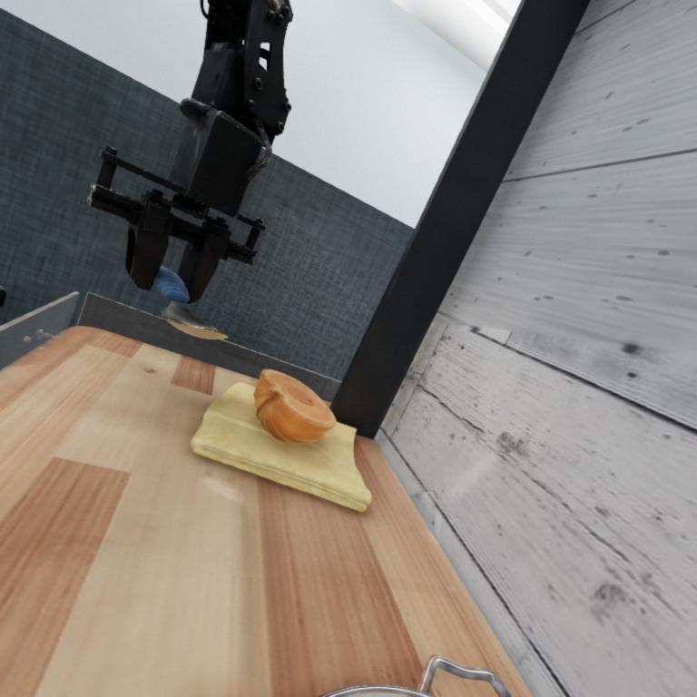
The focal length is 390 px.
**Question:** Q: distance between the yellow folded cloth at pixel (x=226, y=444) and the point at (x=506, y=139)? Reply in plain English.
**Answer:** Roughly 11.1 inches in a straight line.

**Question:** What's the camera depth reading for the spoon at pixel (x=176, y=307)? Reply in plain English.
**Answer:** I'd say 8.8 inches.

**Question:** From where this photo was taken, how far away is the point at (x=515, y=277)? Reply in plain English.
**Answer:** 9.7 inches, roughly.

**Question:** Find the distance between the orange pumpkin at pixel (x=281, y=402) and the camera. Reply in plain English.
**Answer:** Estimated at 9.0 inches.

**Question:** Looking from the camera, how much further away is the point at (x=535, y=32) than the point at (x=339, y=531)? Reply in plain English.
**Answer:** The point at (x=535, y=32) sits 2.7 inches further back.

